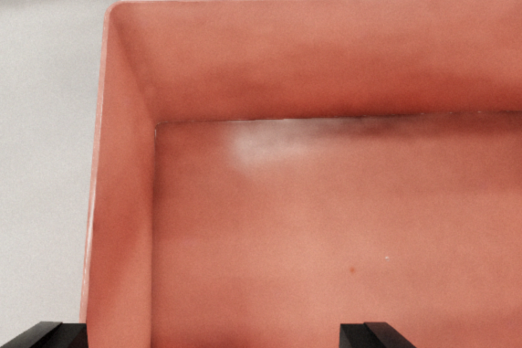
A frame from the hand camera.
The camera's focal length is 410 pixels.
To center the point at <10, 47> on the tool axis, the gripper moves 0.172 m to the left and 0.110 m up.
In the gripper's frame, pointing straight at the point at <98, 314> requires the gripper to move down.
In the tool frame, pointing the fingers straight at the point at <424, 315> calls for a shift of 0.119 m to the right and 0.059 m down.
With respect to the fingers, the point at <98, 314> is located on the left.
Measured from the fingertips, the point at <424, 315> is 0.179 m away.
